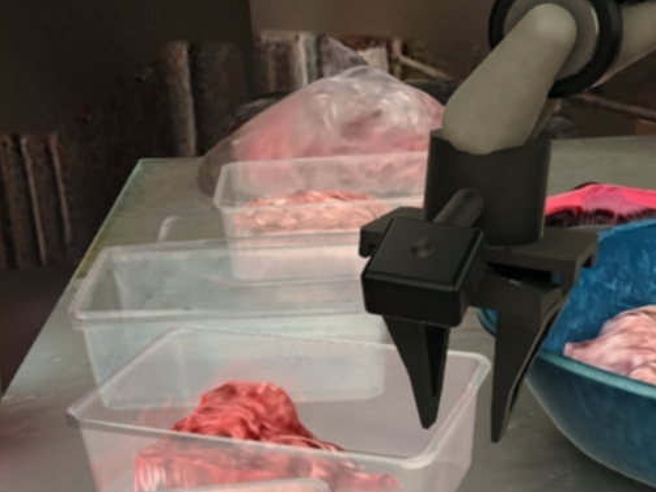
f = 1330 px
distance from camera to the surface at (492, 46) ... 58.2 cm
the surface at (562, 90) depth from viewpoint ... 57.3 cm
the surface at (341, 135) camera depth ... 113.9 cm
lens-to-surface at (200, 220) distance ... 114.3 cm
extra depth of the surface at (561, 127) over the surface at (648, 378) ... 89.6 cm
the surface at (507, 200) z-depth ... 59.4 cm
